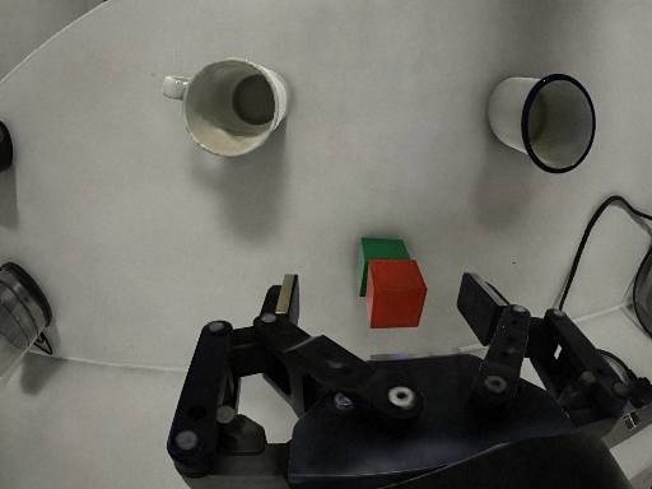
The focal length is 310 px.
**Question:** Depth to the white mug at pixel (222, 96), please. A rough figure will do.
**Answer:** About 0.24 meters

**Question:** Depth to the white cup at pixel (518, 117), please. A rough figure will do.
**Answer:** About 0.22 meters

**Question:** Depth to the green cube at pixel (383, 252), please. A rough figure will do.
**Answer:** About 0.33 meters

